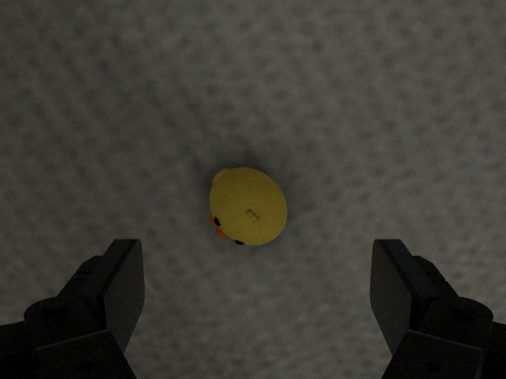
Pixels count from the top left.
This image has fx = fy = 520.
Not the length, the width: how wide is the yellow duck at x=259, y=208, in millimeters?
roughly 31 millimeters
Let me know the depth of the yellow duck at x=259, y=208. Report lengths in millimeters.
roughly 198 millimeters
